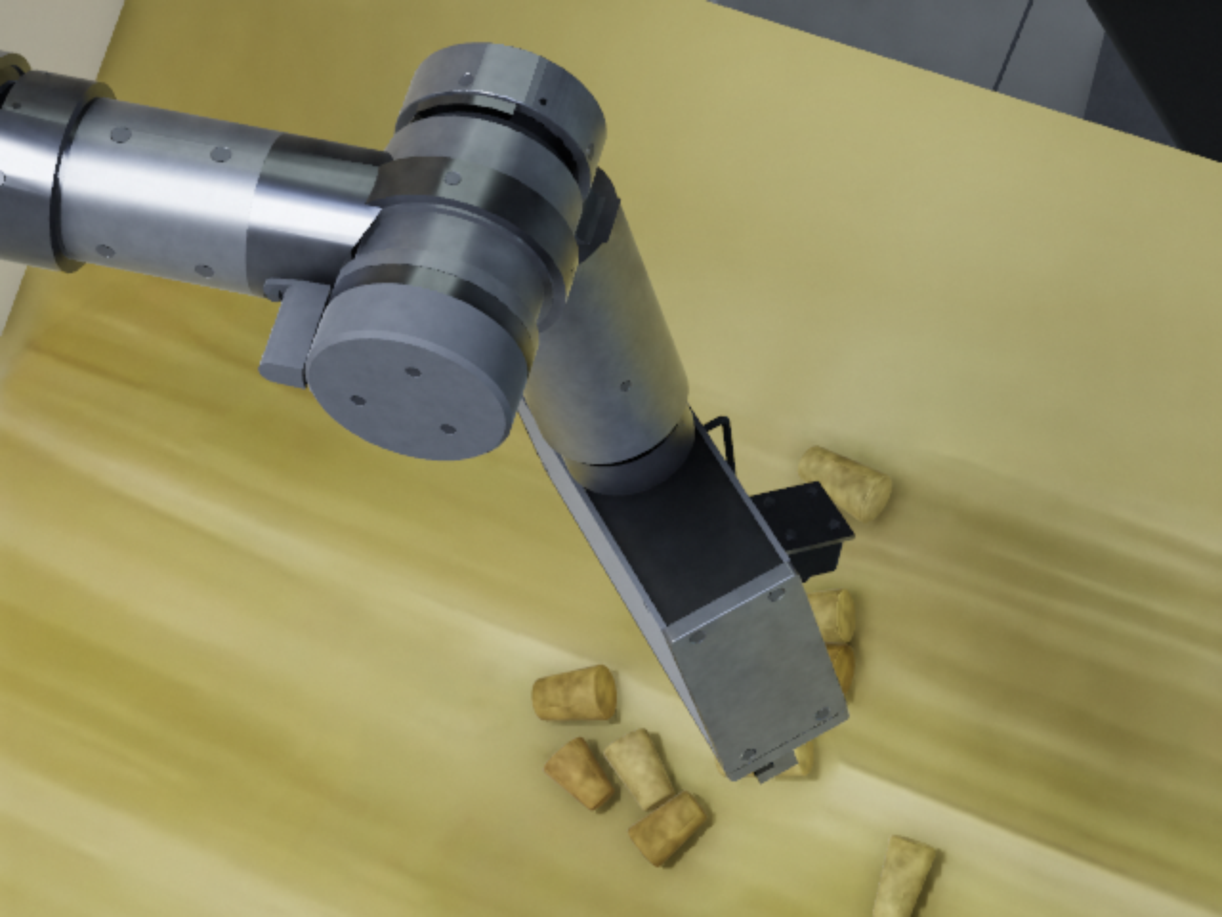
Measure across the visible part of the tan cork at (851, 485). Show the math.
Real size ≈ 4.0 cm
Edge pixels: (800, 460), (885, 503)
Apparent size = √((885 − 800)² + (503 − 460)²) = 95 px
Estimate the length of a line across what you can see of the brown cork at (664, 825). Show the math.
Real size ≈ 3.2 cm
Edge pixels: (639, 851), (694, 796)
Apparent size = √((694 − 639)² + (851 − 796)²) = 78 px
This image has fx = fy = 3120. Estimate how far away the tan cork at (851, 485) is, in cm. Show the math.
Depth = focal length × real size / apparent size = 3120 × 4.0 / 95 = 131.4 cm
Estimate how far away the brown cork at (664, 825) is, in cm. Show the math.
Depth = focal length × real size / apparent size = 3120 × 3.2 / 78 = 128.0 cm
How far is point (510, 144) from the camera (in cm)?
82.1
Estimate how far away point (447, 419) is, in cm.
81.0
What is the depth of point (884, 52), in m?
2.145
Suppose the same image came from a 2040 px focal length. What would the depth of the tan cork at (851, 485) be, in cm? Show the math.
Depth = focal length × real size / apparent size = 2040 × 4.0 / 95 = 85.9 cm
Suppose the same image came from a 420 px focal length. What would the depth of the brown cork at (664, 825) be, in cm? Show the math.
Depth = focal length × real size / apparent size = 420 × 3.2 / 78 = 17.2 cm
